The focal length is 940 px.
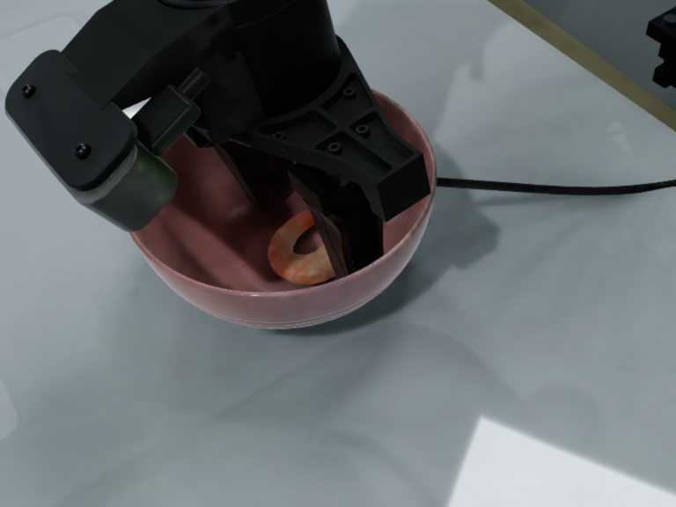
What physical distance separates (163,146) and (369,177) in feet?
0.219

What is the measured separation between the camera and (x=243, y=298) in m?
0.350

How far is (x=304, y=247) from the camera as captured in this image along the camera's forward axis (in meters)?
0.429

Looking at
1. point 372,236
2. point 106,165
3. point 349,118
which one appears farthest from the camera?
point 372,236

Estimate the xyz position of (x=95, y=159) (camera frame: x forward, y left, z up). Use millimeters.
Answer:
(286, 74, 28)

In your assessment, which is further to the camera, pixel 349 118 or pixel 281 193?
pixel 281 193

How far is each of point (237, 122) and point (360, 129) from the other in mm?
43

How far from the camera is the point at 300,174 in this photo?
34.3 centimetres

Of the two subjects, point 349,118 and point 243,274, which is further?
point 243,274

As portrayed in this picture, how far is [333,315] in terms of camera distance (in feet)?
1.217

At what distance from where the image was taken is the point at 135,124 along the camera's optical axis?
0.948ft

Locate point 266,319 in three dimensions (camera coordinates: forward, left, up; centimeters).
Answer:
(36.4, 2.8, -2.6)

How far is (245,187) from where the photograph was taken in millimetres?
428

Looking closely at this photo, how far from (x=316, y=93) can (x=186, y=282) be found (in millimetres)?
86

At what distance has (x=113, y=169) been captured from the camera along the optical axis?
0.284 metres

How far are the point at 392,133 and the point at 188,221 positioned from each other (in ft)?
0.469

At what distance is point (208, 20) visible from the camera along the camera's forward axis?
301 millimetres

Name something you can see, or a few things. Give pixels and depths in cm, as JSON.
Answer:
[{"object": "shrimp", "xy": [316, 266], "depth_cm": 40.6}]
